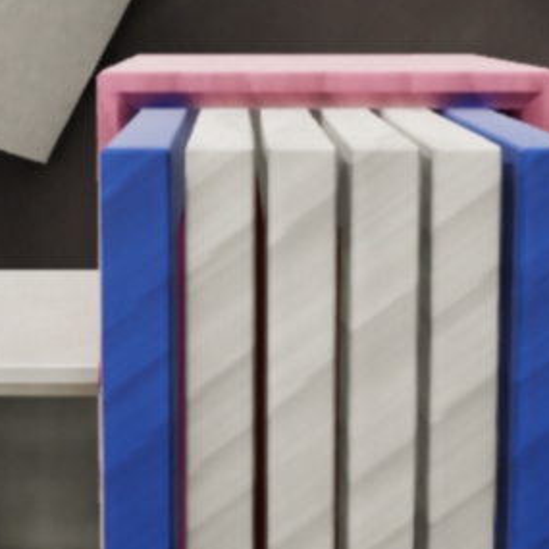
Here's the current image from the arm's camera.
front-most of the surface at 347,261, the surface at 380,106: the surface at 347,261
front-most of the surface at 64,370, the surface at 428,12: the surface at 64,370
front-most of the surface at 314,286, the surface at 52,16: the surface at 314,286
